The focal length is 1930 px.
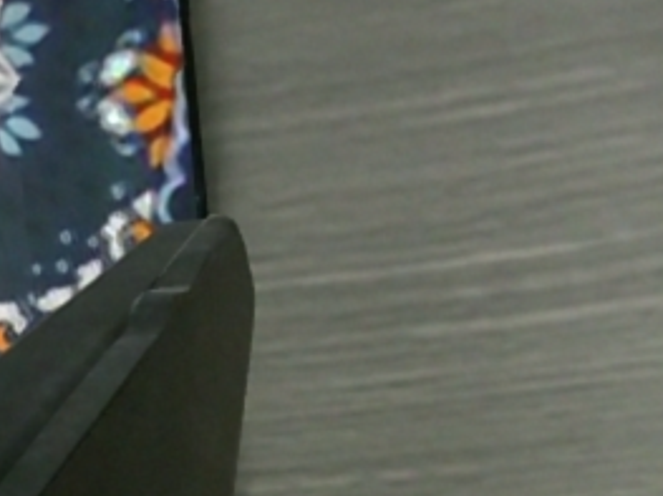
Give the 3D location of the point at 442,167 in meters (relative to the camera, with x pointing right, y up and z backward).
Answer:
(0.019, 0.013, -0.322)

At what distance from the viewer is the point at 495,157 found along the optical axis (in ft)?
1.05

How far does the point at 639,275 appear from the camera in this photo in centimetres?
31.7

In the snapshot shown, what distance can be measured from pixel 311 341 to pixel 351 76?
4.7cm

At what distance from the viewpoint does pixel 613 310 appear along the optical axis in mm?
319

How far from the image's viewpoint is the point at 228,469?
14.6cm

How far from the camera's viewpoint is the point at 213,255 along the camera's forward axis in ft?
0.46

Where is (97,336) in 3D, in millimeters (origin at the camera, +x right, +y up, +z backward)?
(-14, -5, -120)

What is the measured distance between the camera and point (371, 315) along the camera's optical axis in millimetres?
332

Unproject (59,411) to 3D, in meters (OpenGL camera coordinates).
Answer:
(-0.015, -0.009, -0.109)

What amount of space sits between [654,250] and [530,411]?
36mm

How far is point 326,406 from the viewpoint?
0.34 m

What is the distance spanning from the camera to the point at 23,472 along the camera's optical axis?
0.329ft

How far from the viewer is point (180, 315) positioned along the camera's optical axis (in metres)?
0.13
